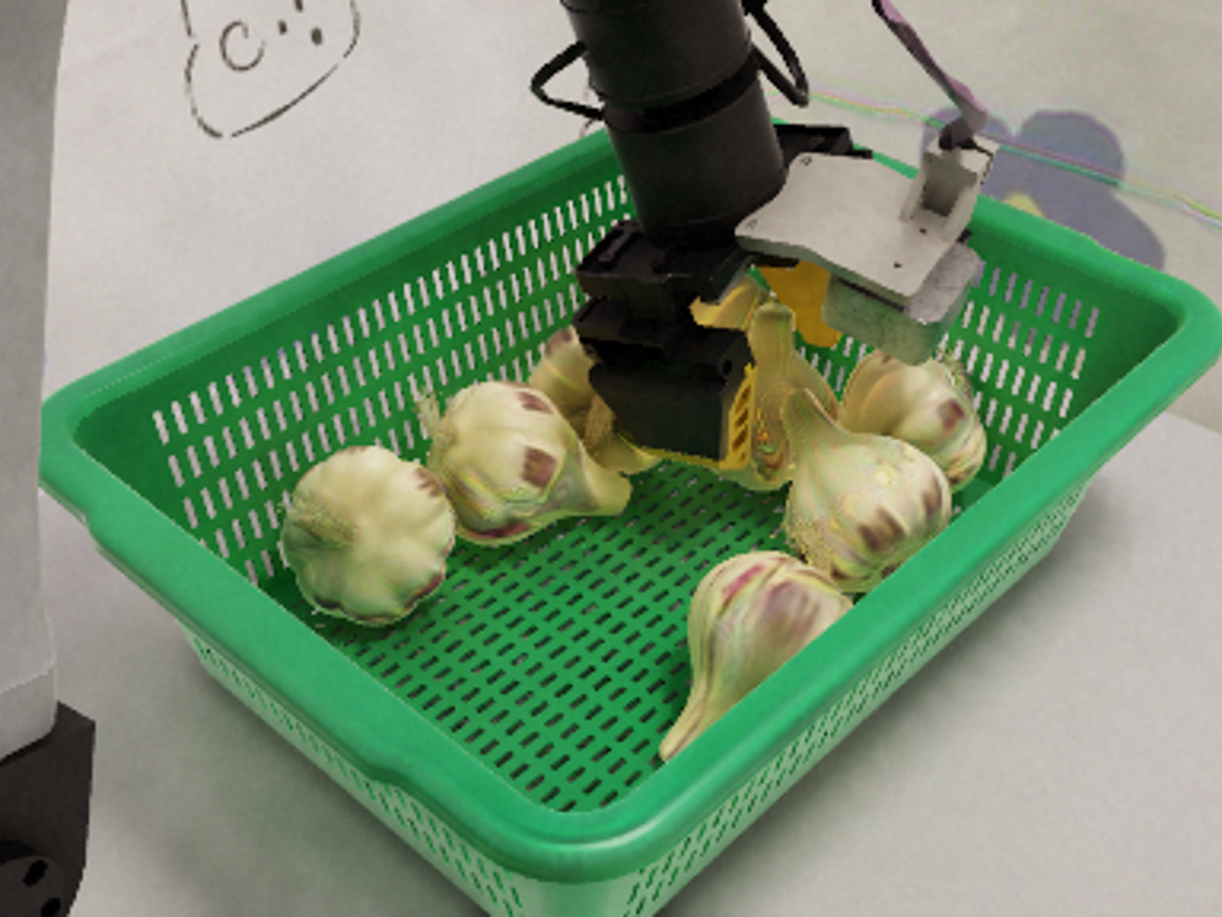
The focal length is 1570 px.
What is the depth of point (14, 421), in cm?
31.9
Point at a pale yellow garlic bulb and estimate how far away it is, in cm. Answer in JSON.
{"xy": [393, 542], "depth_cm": 54.9}
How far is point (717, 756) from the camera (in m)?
0.396
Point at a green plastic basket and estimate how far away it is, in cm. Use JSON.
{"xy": [202, 587], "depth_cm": 44.3}
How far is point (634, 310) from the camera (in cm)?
56.1
